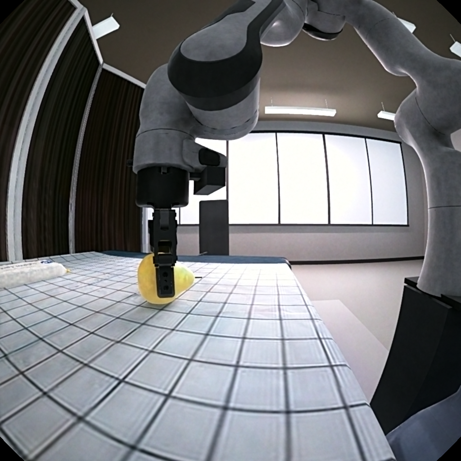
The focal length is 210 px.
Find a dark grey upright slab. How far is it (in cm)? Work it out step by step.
Pixel: (213, 237)
Edge pixels: (198, 227), (229, 227)
Apparent size = 229 - 198 = 31 px
True size ≈ 21.8 cm
Distance from the camera = focal length · true size / apparent size = 210 · 21.8 / 31 = 147.7 cm
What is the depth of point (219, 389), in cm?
11.7
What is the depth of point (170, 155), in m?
0.243
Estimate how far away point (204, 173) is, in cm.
27.3
